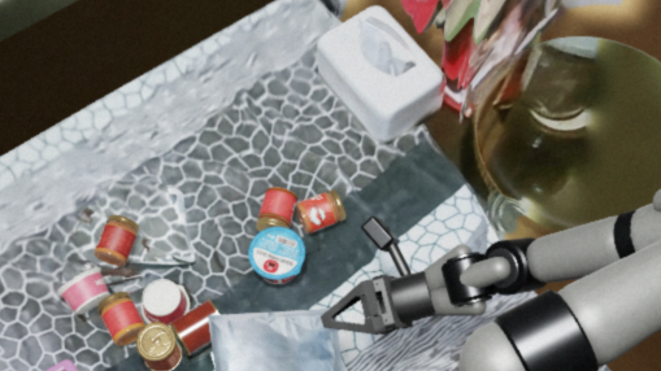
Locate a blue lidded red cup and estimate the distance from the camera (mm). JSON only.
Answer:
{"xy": [281, 248], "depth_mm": 1469}

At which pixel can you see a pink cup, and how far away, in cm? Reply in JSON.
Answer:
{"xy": [95, 291], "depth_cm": 143.6}

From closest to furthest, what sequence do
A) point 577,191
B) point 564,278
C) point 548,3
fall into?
point 564,278
point 577,191
point 548,3

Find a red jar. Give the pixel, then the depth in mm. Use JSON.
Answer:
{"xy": [121, 322], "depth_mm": 1421}

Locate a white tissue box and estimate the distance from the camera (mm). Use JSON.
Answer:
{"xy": [377, 84], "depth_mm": 1530}

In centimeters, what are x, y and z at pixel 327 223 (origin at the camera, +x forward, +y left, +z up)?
(150.5, 0.4, -5.6)

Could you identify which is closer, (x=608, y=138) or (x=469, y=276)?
(x=469, y=276)

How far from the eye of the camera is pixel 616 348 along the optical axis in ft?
2.991

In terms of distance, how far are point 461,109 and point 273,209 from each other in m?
0.328

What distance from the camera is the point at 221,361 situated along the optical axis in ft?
4.029

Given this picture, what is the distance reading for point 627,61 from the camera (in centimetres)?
159.6

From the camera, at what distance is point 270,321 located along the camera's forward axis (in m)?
1.263

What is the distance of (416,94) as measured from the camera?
1.523m

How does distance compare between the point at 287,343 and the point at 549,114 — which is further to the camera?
the point at 549,114

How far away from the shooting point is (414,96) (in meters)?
1.522

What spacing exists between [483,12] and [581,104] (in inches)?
8.67

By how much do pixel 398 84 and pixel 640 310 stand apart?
0.694 metres

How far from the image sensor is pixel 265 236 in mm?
1478

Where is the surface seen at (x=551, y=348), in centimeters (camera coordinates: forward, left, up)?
(89.8, -19.3, -14.3)

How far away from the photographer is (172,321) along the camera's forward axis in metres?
1.457

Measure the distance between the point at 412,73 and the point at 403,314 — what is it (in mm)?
436
